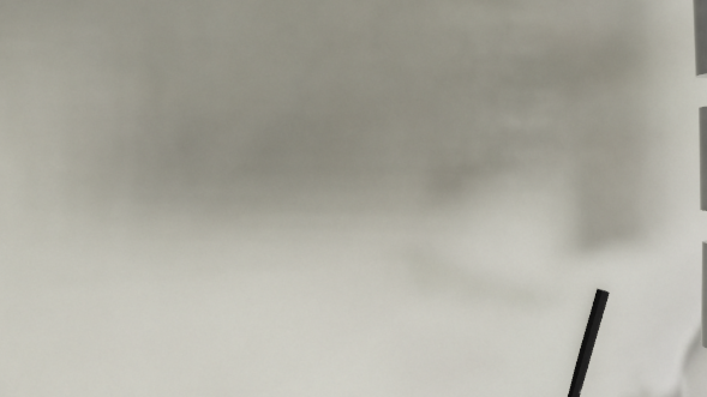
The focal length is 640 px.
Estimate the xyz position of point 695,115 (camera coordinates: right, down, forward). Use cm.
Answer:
(12.6, -3.0, 21.7)

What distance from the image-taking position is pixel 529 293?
0.203 m

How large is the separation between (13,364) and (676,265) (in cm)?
20.4

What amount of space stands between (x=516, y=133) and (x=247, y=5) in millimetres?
87

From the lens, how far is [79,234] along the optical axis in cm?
16.3

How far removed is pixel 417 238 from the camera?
0.189 meters

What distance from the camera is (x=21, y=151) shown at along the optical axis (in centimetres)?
15.8

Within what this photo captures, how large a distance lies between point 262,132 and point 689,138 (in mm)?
152

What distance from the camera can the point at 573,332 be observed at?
0.688ft

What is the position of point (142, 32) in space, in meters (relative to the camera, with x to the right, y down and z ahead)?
(-0.049, -0.040, 0.163)

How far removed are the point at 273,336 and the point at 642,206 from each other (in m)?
0.132

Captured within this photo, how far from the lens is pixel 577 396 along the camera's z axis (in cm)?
21.0

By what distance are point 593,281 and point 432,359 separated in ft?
0.206

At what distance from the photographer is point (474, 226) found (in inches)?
7.64

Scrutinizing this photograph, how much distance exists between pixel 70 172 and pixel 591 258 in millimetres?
155

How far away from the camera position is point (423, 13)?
18.3 cm

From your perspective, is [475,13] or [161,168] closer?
[161,168]

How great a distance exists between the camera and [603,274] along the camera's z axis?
0.211 meters

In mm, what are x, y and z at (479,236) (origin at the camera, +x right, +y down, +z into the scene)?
(40, 12, 195)
